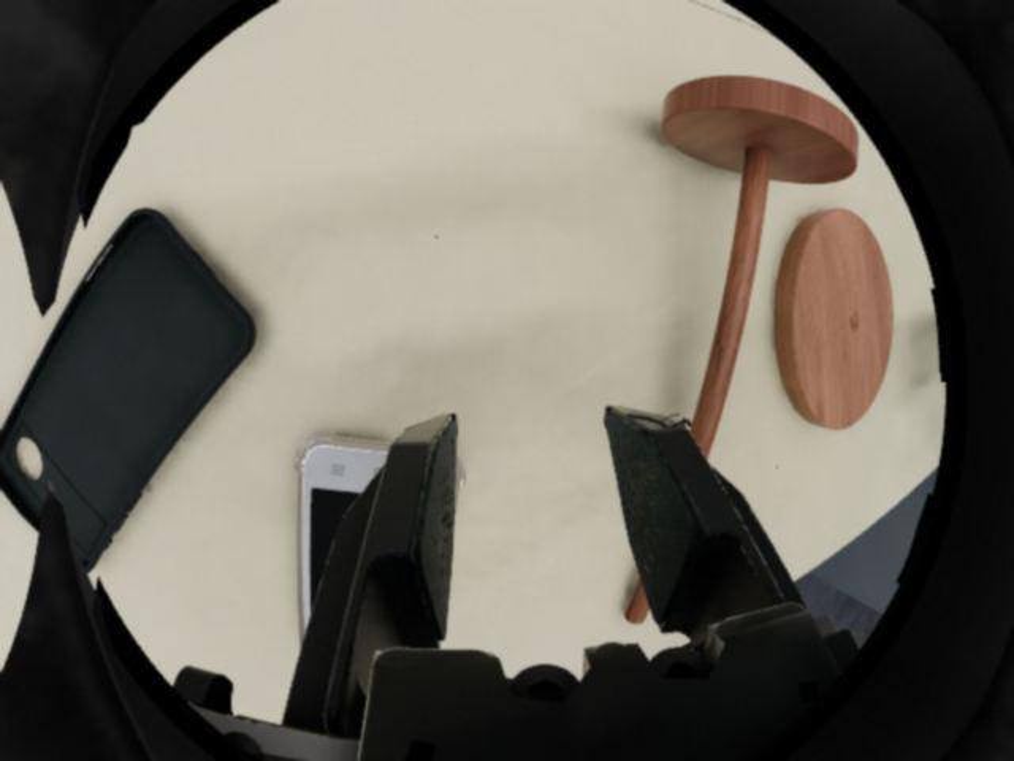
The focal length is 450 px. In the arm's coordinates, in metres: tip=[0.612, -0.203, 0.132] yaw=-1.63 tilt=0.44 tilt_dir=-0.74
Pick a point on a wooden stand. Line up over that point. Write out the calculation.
Wooden stand: at (732, 107)
Going straight down, the gripper lands at: (468, 378)
Gap right in the image ≈ 0.079 m
Gap up in the image ≈ 0.096 m
Image right, in the arm's axes = (cos(yaw), sin(yaw)) = (cos(-1.63), sin(-1.63)) = (-0.059, -0.998)
Image up, in the arm's axes = (-sin(yaw), cos(yaw)) = (0.998, -0.059)
Move = gap right × image right + gap up × image up = 0.079 × (-0.059, -0.998) + 0.096 × (0.998, -0.059) = (0.091, -0.085) m
Target = tip + move = (0.612, -0.203) + (0.091, -0.085) = (0.703, -0.288) m
Length of the move = √(0.091² + (-0.085)²) = 0.125 m
Lined up already (within 0.02 m)? 0.125 ≥ 0.02, so no
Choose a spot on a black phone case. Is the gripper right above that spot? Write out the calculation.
Black phone case: at (99, 363)
Going straight down, the gripper lands at: (468, 378)
Gap right in the image ≈ -0.151 m
Gap up in the image ≈ 0.020 m
Image right, in the arm's axes = (cos(yaw), sin(yaw)) = (cos(-1.63), sin(-1.63)) = (-0.059, -0.998)
Image up, in the arm's axes = (-sin(yaw), cos(yaw)) = (0.998, -0.059)
Move = gap right × image right + gap up × image up = -0.151 × (-0.059, -0.998) + 0.020 × (0.998, -0.059) = (0.029, 0.150) m
Target = tip + move = (0.612, -0.203) + (0.029, 0.150) = (0.641, -0.053) m
Length of the move = √(0.029² + 0.150²) = 0.153 m
Lined up (within 0.02 m)? 0.153 ≥ 0.02, so no
